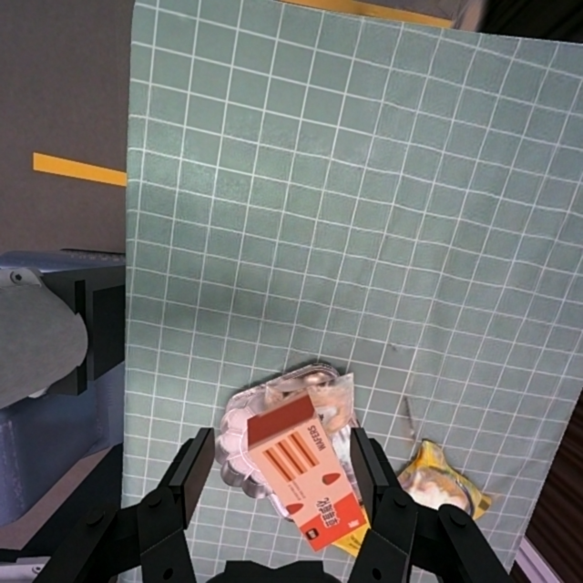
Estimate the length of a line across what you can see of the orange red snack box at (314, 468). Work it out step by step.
Actual size ≈ 8.7 cm
Opposite edges: (273, 489), (337, 458)
Size in pixels = sqrt((337 - 273)^2 + (489 - 458)^2) = 71 px
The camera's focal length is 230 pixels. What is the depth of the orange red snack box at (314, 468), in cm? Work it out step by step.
Distance = focal length * actual size / size in pixels = 230 * 8.7 / 71 = 28.2 cm
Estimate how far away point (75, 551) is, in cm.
7.4
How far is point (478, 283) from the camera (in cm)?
32.3
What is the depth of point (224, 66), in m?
0.272
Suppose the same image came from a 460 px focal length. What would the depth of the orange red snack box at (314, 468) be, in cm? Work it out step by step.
Distance = focal length * actual size / size in pixels = 460 * 8.7 / 71 = 56.4 cm
